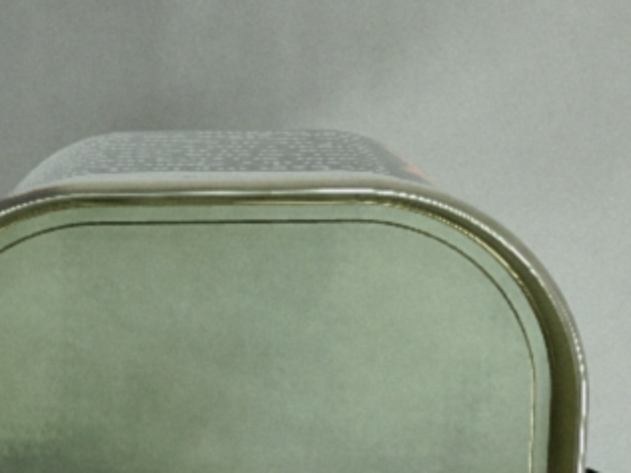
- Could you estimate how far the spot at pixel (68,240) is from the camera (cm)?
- 10.7cm
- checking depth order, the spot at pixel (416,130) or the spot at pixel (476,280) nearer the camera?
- The spot at pixel (476,280)
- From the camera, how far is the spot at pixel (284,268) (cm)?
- 10.9cm
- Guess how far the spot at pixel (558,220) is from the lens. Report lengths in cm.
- 21.4cm
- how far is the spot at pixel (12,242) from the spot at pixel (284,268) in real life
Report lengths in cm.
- 2.1cm
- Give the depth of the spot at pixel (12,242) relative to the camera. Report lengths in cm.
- 10.7cm
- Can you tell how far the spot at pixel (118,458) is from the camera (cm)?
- 11.1cm
